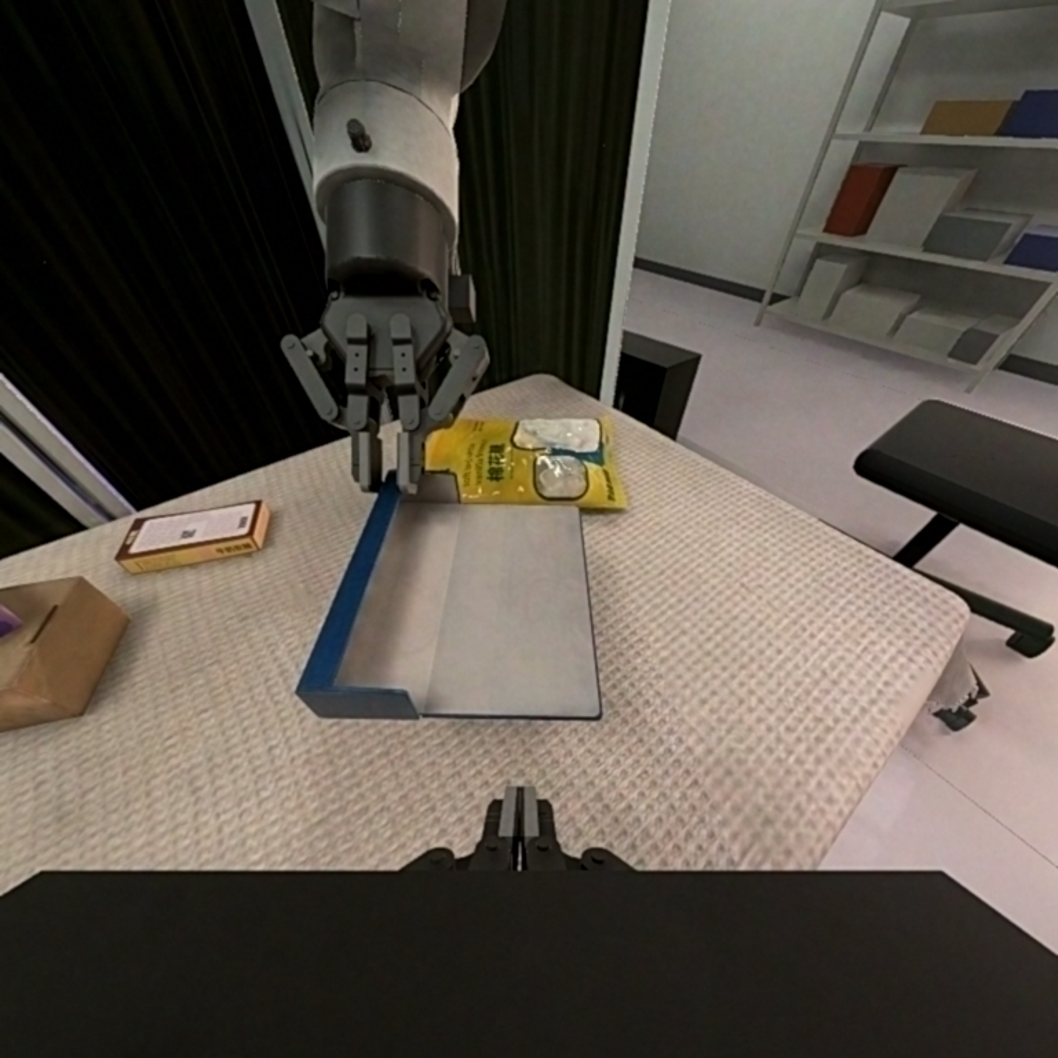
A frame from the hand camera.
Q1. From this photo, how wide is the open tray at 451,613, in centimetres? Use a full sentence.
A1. The real-world width of the open tray at 451,613 is close to 14.2 centimetres.

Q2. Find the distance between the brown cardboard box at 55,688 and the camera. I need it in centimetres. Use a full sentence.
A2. The brown cardboard box at 55,688 has a depth from the camera of 27.4 centimetres.

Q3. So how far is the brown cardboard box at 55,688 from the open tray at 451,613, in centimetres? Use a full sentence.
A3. In the real scene, the brown cardboard box at 55,688 and the open tray at 451,613 are separated by 28.2 centimetres, point to point.

